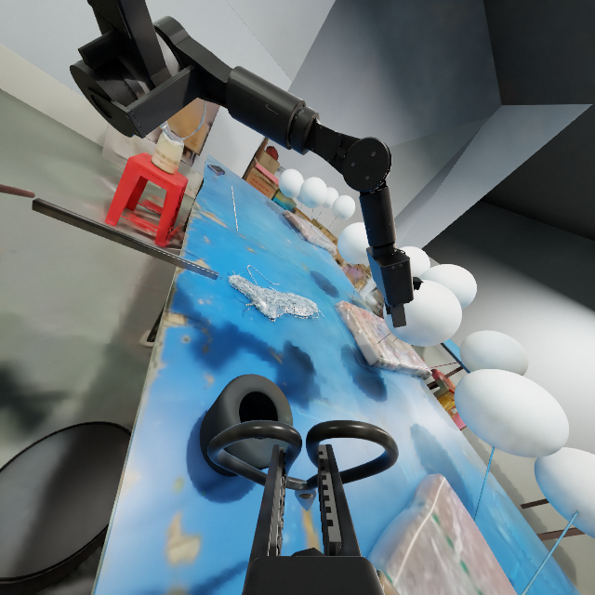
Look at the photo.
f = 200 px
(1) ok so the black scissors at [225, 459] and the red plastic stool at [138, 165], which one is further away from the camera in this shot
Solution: It's the red plastic stool.
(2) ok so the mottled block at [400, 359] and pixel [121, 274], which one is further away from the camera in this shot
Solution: It's pixel [121, 274].
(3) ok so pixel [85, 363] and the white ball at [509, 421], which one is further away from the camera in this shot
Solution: It's pixel [85, 363].
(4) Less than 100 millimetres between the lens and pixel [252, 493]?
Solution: Nope
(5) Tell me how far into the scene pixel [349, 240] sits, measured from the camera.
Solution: Roughly 89.8 centimetres from the viewpoint.
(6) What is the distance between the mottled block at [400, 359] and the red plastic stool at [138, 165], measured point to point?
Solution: 185.4 centimetres
